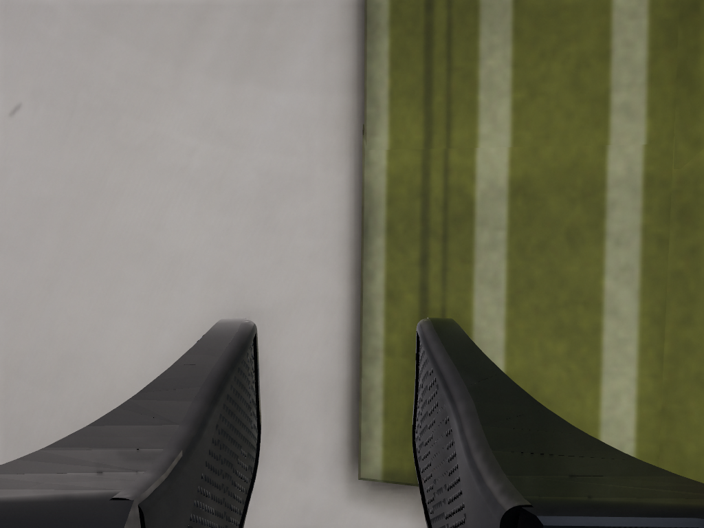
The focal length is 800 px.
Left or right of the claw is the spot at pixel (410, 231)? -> Right
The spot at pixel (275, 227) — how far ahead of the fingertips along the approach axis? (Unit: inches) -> 2.1 in
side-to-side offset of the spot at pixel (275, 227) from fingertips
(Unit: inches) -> Left: 0.6 in
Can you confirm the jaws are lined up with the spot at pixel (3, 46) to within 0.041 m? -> No
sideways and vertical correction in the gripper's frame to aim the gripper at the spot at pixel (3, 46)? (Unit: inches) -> Left: 3.3 in; up: 1.6 in
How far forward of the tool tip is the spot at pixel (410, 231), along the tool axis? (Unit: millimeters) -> 42 mm
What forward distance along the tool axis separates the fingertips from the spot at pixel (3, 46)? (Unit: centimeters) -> 8.3 cm
